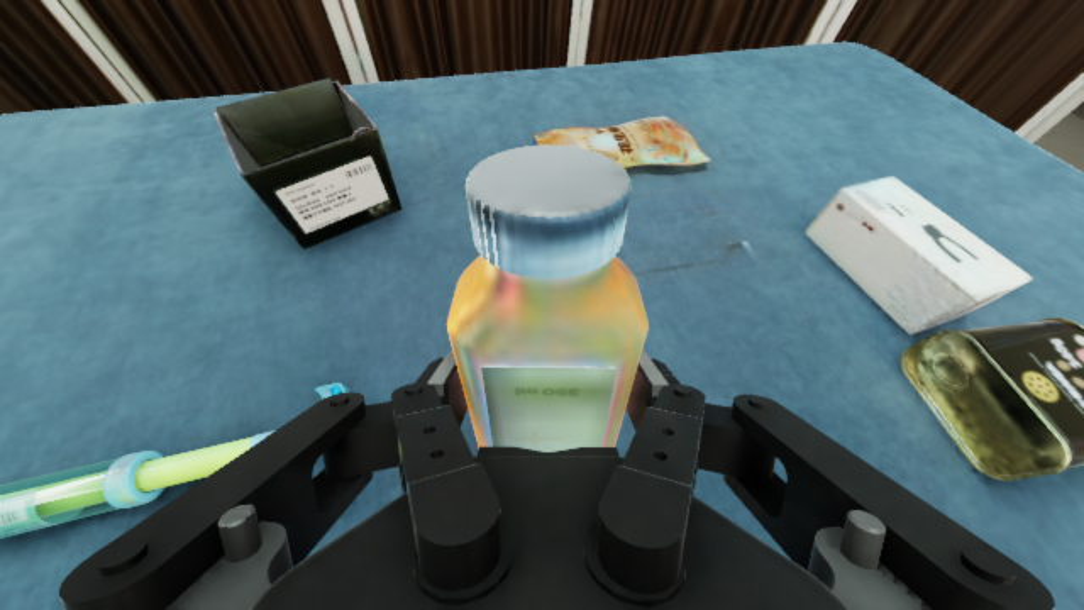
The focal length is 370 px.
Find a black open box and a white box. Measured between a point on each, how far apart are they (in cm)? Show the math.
Black open box: pixel (344, 155), depth ≈ 30.1 cm
White box: pixel (866, 222), depth ≈ 31.7 cm
Gap across the image ≈ 44.0 cm
Depth gap = 31.7 - 30.1 = 1.6 cm
Straight-line distance = √(gap across the image² + depth gap²) = √(44.0² + 1.6²) = 44.0 cm
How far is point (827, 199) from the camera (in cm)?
40.5
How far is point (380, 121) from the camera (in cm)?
46.5
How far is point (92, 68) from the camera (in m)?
0.75
